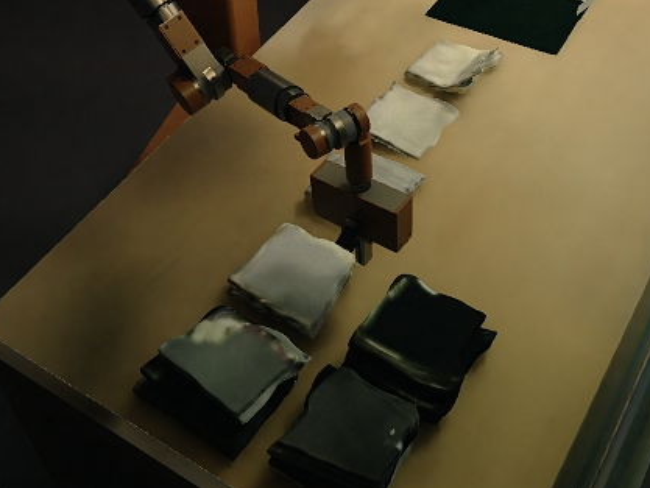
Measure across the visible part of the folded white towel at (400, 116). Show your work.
True size ≈ 14.6 cm
Endpoints: (372, 102), (439, 136)
Size in pixels = √((439 - 372)² + (136 - 102)²) = 75 px
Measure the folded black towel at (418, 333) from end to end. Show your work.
True size ≈ 14.9 cm
Endpoints: (372, 309), (459, 355)
Size in pixels = √((459 - 372)² + (355 - 309)²) = 98 px
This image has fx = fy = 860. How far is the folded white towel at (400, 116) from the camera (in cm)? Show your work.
Depth = focal length · true size / size in pixels = 860 · 14.6 / 75 = 167.4 cm
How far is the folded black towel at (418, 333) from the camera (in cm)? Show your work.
Depth = focal length · true size / size in pixels = 860 · 14.9 / 98 = 130.8 cm
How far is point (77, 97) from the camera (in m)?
2.971
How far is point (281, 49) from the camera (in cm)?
187.9
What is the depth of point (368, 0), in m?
1.978
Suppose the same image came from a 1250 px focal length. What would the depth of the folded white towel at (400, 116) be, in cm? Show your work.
Depth = focal length · true size / size in pixels = 1250 · 14.6 / 75 = 243.3 cm
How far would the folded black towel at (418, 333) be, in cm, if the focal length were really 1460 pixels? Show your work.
Depth = focal length · true size / size in pixels = 1460 · 14.9 / 98 = 222.0 cm
